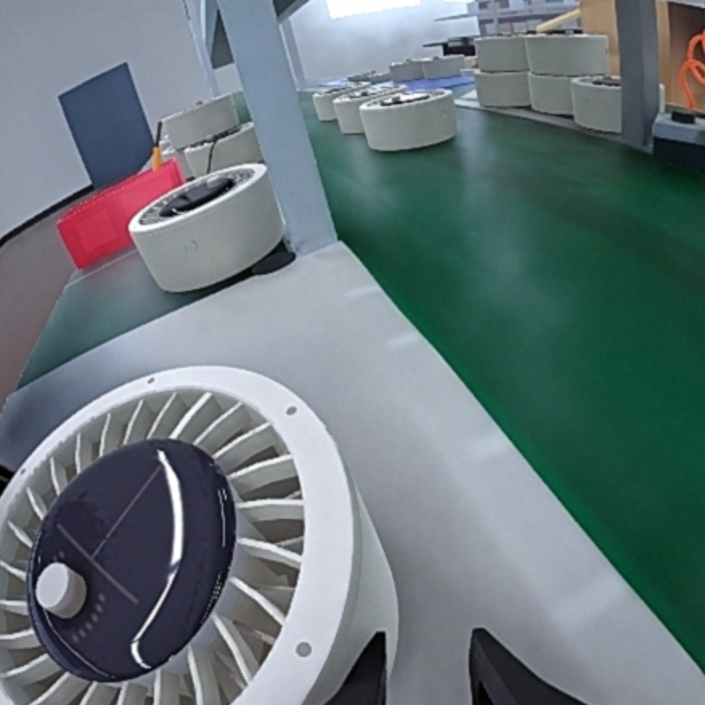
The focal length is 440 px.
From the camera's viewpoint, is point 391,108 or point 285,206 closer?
point 285,206

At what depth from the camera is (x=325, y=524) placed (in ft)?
0.303

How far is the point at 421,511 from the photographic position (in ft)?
0.527

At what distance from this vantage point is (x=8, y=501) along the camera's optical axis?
0.121 meters

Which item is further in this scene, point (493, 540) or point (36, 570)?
point (493, 540)

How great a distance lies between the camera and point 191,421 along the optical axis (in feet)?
0.452

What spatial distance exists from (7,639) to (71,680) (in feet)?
0.100

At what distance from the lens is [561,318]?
0.755ft

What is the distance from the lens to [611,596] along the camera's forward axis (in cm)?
11.2

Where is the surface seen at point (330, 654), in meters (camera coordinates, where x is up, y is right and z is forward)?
(-0.058, -0.006, 0.070)

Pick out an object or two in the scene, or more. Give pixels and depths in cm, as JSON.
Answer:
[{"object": "grey upright post", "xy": [257, 73], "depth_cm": 26.3}]

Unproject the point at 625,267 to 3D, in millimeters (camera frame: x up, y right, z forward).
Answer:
(57, 183, 250)

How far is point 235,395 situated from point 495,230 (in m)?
0.269

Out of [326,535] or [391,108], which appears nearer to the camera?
[326,535]

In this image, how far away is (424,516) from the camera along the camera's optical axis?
0.520ft

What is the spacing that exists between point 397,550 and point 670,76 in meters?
0.962

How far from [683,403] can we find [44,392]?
1.447ft

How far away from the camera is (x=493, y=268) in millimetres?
285
